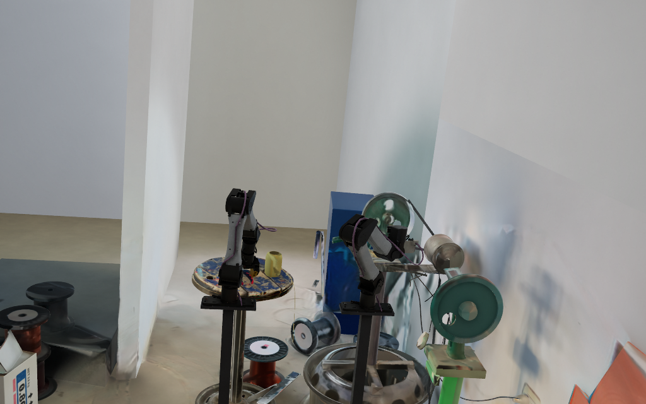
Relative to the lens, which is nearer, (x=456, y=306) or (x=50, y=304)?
(x=456, y=306)

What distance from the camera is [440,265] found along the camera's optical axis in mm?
2843

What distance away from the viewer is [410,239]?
108.22 inches

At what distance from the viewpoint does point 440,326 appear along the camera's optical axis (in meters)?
2.097

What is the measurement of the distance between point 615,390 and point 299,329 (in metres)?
2.341

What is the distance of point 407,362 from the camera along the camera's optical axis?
10.574 ft

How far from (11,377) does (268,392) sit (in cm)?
115.6

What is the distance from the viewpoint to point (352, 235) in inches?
93.33

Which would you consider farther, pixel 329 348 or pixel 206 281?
pixel 329 348

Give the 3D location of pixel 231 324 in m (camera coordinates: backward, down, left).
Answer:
(-2.523, 0.472, 0.355)

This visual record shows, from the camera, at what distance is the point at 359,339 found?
2.596 metres

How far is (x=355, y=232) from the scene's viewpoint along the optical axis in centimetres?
236.8

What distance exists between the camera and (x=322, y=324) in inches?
157.13

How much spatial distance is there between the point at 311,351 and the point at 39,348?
1.505 m

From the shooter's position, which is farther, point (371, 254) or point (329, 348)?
point (329, 348)

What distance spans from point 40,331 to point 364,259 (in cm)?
177.8

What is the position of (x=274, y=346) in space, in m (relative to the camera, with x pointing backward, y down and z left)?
(-3.556, 0.789, 0.263)
